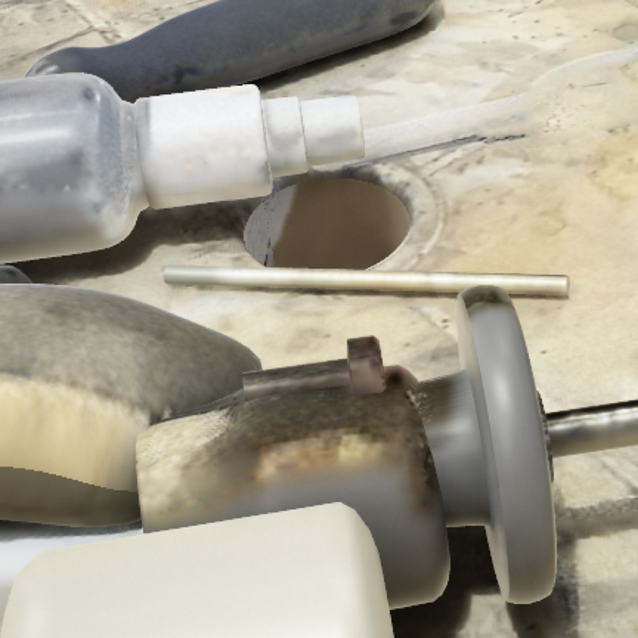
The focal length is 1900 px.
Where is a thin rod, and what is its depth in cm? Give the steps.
Pixel: (344, 282)
Edges: (164, 274), (569, 285)
Size in the image = √((569 − 164)² + (285 − 274)²) = 405 px
Real size ≈ 9.5 cm
Distance = focal length × real size ÷ size in the image = 1900 × 9.5 ÷ 405 = 44.6 cm
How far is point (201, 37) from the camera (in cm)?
49.1
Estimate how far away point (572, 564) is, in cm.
37.1
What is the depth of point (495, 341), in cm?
33.3
